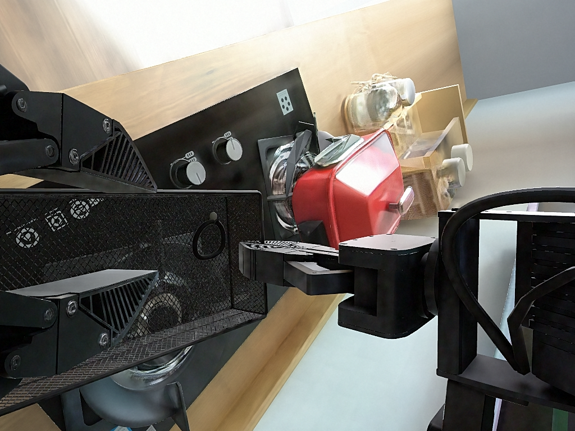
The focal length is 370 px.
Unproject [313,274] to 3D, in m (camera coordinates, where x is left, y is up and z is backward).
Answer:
(-0.017, -0.038, -0.242)

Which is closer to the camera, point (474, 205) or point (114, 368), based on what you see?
point (474, 205)

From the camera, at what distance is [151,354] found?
0.26m

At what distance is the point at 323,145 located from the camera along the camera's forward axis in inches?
29.98

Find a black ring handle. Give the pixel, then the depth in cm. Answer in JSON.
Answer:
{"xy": [200, 257], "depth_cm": 33.3}

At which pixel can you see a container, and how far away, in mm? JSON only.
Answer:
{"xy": [368, 109], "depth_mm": 988}

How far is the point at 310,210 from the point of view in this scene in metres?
0.65

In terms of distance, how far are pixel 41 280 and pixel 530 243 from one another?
323 millimetres

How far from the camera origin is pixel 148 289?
17.7 centimetres

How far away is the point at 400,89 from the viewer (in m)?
1.03

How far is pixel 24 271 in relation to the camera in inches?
9.33

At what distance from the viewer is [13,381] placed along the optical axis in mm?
107

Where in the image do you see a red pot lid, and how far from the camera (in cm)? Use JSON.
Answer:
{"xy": [370, 180], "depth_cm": 67.9}

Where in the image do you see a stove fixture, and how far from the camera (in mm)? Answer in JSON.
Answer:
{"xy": [307, 134], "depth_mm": 784}

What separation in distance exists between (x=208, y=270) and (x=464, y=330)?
0.22 meters

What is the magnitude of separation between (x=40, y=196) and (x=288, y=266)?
0.17m

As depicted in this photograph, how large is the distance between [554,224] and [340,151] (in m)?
0.58

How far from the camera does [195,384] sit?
556mm

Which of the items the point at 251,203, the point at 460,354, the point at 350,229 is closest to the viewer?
the point at 460,354

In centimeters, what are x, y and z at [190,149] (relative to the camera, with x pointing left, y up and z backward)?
(15.9, 10.7, -60.9)

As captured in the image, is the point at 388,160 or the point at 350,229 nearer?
the point at 350,229
